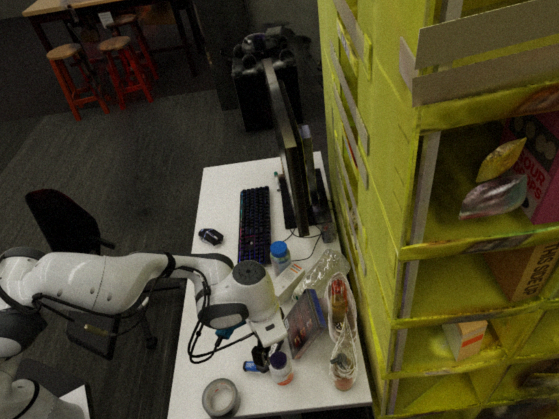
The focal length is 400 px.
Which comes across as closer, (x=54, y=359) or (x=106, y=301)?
(x=106, y=301)

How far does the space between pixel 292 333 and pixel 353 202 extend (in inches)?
18.40

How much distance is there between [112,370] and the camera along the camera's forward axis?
2.083 m

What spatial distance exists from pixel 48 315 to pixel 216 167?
56.06 inches

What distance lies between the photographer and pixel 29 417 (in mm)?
988

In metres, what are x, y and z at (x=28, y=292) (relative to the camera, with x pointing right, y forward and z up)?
(-0.446, 0.709, -0.147)

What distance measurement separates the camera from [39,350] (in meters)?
2.234

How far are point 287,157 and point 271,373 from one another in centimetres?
62.1

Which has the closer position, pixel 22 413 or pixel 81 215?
pixel 22 413

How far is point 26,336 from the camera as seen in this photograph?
69.5cm

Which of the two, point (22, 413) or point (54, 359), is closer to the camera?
point (22, 413)

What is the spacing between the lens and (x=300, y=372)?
1193 mm

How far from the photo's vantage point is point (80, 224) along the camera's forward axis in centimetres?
206.9

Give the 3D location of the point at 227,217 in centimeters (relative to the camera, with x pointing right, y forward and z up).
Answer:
(-22.4, 171.8, -3.4)

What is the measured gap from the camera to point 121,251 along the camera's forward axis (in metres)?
2.698

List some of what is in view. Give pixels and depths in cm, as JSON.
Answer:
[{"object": "dark box", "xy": [308, 325], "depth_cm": 116.5}, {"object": "black computer monitor", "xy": [299, 198], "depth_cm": 129.4}, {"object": "white bottle", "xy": [282, 377], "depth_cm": 112.7}, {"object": "orange bottle", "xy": [347, 374], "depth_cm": 104.2}, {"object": "gray duct tape roll", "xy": [218, 417], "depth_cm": 110.3}]

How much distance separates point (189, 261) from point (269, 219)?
753 mm

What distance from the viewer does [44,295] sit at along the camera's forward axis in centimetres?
68.7
